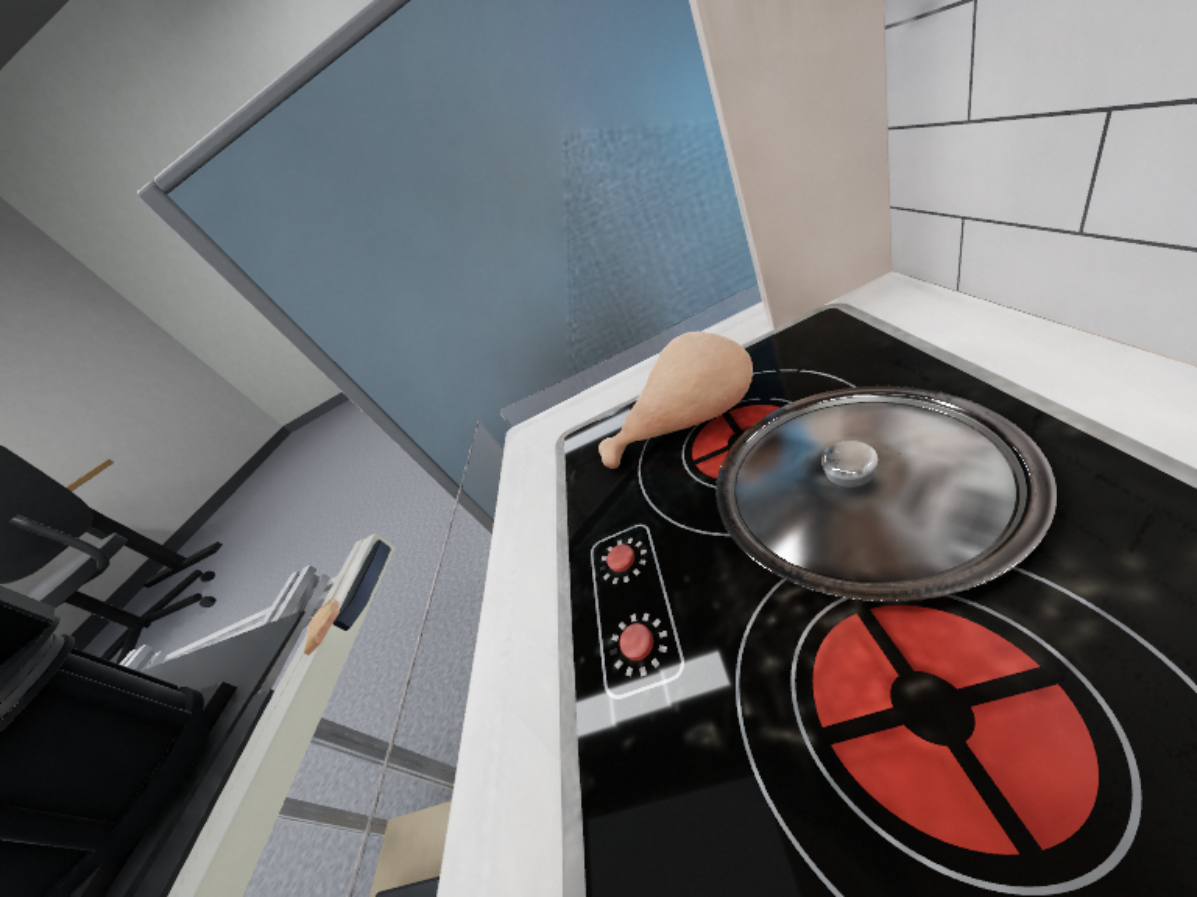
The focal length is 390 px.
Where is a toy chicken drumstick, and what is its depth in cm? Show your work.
Location: (697, 372)
Edges: (653, 364), (685, 427)
Size in pixels = √((685 - 653)² + (427 - 364)²) = 71 px
Real size ≈ 3.6 cm
Distance = focal length × real size / size in pixels = 390 × 3.6 / 71 = 19.8 cm
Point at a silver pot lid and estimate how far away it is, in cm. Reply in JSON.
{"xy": [917, 525], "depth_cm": 12.2}
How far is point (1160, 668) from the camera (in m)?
0.084
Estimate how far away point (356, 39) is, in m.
0.243
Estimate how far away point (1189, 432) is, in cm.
11.4
